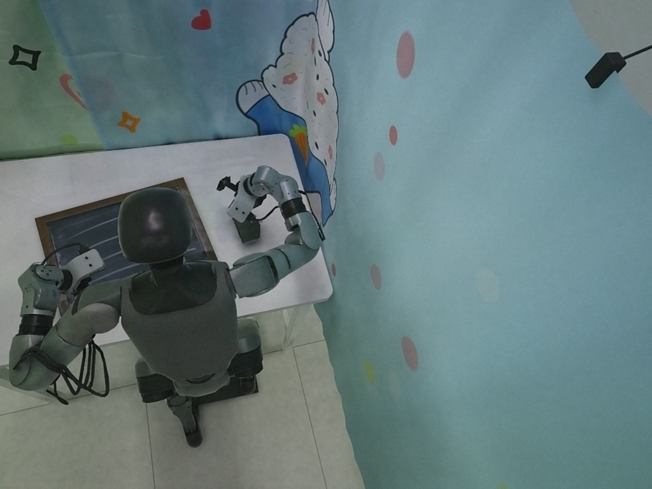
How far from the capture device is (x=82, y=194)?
125.0cm

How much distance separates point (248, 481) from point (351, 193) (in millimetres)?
1243

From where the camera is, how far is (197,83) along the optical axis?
1.181 meters

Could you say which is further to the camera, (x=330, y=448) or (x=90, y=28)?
(x=330, y=448)

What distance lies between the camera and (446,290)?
2.168 feet

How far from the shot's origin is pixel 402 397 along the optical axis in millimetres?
885

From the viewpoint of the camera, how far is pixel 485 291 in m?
0.573

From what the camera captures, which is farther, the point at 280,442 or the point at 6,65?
the point at 280,442

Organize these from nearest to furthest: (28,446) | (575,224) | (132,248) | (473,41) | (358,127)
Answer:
(575,224) < (473,41) < (132,248) < (358,127) < (28,446)

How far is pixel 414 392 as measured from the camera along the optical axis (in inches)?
32.59

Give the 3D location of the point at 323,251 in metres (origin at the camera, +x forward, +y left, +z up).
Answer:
(1.310, 0.007, -0.020)

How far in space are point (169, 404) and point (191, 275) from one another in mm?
890

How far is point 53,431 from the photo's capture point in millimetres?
1621

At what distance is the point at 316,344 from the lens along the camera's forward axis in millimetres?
1930

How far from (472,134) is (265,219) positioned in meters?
0.856

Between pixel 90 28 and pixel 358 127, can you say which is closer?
pixel 358 127

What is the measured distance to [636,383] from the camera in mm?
382

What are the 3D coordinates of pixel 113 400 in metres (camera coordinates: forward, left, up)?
(1.699, 0.810, -0.592)

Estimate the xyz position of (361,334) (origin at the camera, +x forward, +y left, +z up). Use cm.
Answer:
(107.5, -8.7, -21.7)

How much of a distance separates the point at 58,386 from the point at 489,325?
67.16 inches

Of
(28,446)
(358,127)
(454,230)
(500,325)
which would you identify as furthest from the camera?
(28,446)

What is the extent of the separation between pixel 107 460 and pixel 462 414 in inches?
57.50

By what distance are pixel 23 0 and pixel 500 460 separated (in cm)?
122.0
